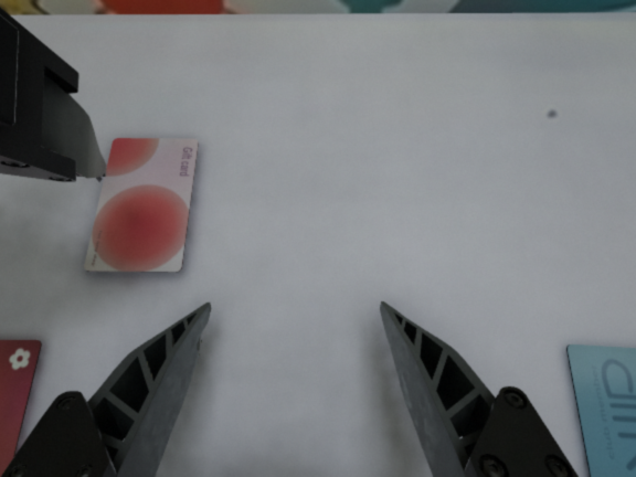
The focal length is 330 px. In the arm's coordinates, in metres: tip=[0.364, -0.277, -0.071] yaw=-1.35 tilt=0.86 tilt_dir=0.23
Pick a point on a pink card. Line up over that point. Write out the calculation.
Pink card: pixel (137, 173)
Spot straight below the gripper: (297, 312)
Error right in the picture ≈ -0.096 m
Error up in the picture ≈ 0.082 m
Picture right, in the arm's axes = (cos(yaw), sin(yaw)) = (cos(-1.35), sin(-1.35)) = (0.219, -0.976)
Picture up, in the arm's axes = (-sin(yaw), cos(yaw)) = (0.976, 0.219)
Move = error right × picture right + error up × picture up = -0.096 × (0.219, -0.976) + 0.082 × (0.976, 0.219) = (0.059, 0.112) m
Target = tip + move = (0.364, -0.277) + (0.059, 0.112) = (0.423, -0.165) m
Distance to move = √(0.059² + 0.112²) = 0.127 m
Lined up before moving (within 0.02 m)? 0.127 ≥ 0.02, so no
